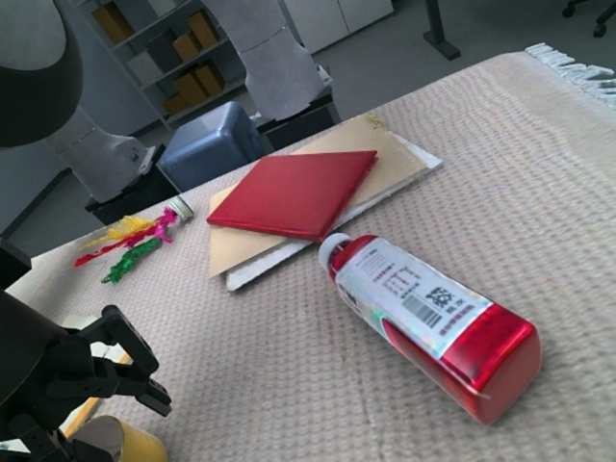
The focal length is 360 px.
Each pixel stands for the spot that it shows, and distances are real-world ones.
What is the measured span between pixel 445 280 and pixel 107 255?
63.5 cm

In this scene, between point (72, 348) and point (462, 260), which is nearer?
point (72, 348)

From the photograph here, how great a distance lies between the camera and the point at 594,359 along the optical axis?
0.749ft

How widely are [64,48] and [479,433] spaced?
0.316 metres

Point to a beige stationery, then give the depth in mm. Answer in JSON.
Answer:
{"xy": [364, 133], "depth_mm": 543}

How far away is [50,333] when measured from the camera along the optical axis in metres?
0.231

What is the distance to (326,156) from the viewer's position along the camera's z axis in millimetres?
510

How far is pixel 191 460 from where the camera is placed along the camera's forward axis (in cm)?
30.2

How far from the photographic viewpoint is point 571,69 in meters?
0.452

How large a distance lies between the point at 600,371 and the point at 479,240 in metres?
0.135

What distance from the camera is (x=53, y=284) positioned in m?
0.685

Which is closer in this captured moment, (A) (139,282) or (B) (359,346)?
(B) (359,346)

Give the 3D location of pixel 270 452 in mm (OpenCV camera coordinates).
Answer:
(-29, 172, 277)

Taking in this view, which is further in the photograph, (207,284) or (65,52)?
(207,284)

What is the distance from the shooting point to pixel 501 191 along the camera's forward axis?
359 mm

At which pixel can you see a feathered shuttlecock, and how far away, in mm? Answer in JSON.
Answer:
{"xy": [126, 258], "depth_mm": 584}

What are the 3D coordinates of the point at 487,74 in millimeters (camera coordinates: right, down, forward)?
(263, -229, 524)

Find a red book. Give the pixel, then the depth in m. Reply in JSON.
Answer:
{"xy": [289, 182], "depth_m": 0.503}

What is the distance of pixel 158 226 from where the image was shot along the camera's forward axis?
0.591 m

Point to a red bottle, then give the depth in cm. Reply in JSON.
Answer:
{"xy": [388, 284], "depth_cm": 26.2}

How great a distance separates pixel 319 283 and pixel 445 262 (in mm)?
128
